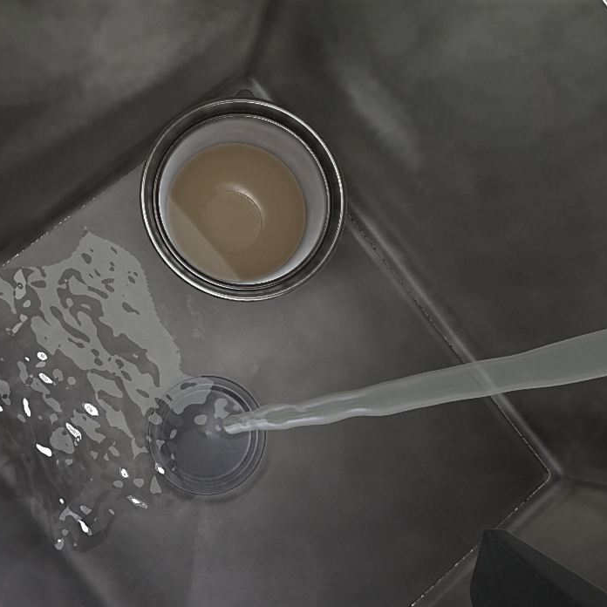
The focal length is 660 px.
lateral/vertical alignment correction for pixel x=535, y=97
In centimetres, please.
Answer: right: 18.7 cm / up: 3.5 cm
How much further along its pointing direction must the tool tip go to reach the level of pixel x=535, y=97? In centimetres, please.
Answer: 31.5 cm
